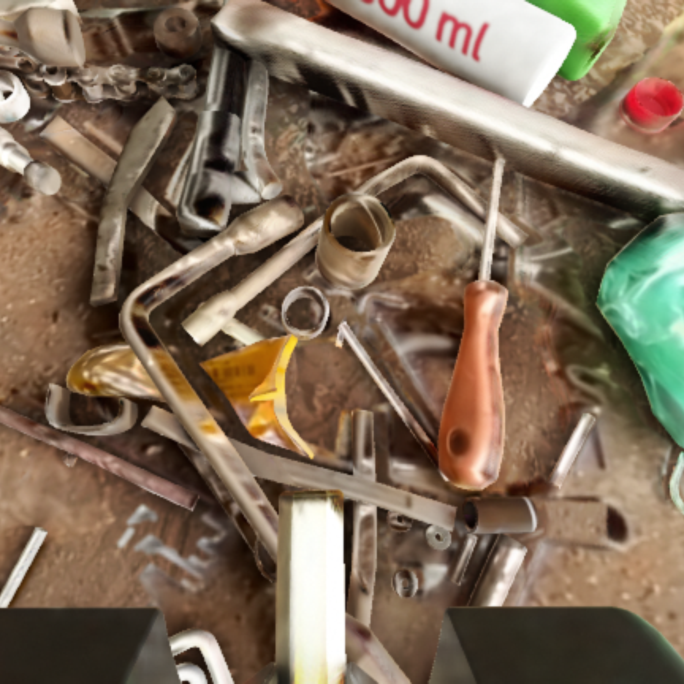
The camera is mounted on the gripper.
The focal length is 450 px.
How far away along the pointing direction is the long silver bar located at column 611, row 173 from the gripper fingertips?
~7.2 inches
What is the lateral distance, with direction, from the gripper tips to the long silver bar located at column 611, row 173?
7.1 inches to the right
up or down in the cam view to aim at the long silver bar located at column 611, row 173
up
